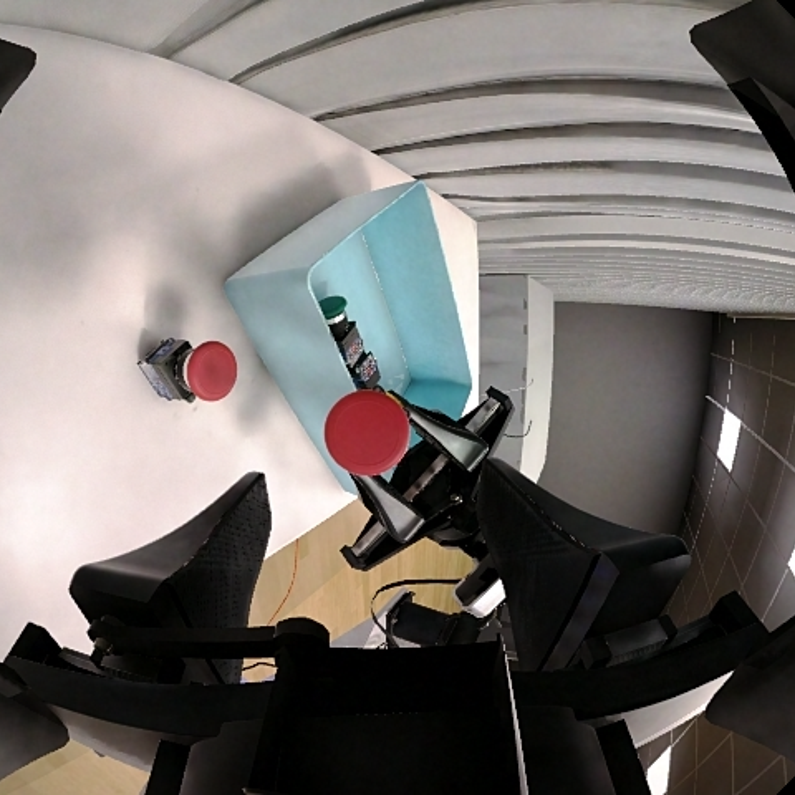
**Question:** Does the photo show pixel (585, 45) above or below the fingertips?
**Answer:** above

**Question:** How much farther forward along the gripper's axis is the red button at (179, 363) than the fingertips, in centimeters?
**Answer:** 11.5 centimeters

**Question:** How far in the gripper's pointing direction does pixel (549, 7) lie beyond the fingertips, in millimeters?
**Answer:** 118 millimeters

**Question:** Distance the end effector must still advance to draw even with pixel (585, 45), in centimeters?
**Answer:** 14.7 centimeters

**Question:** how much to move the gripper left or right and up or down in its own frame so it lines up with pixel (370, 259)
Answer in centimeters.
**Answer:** right 0.3 centimeters, up 6.1 centimeters

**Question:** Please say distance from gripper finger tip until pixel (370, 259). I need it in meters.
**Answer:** 0.416 meters

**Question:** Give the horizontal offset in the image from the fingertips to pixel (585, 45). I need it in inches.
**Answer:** right 6.3 inches

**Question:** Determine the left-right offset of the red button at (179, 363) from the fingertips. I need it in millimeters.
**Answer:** left 122 millimeters

